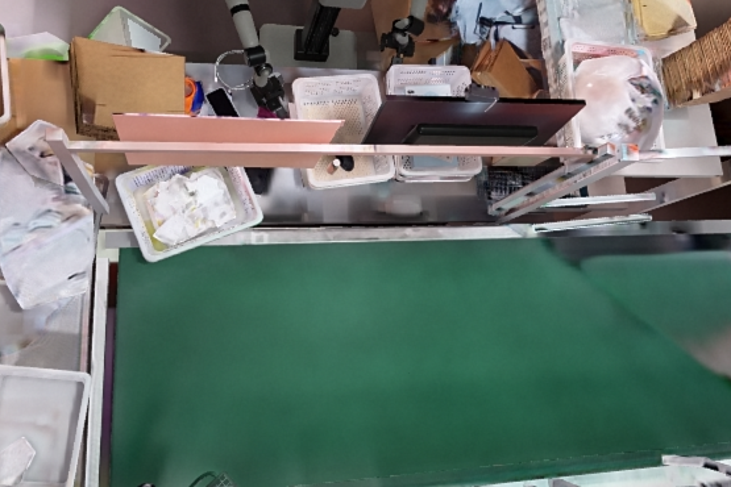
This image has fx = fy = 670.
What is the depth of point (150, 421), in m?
2.115
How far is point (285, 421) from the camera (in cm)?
219.9
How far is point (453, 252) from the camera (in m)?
2.481
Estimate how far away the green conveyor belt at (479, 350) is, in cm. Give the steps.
True size ≈ 78.4 cm
Endpoints: (477, 239), (483, 465)
Size in pixels = √((483 - 477)² + (465 - 239)²) = 226 px
Depth = focal length · true size / size in pixels = 670 · 78.4 / 226 = 232.4 cm
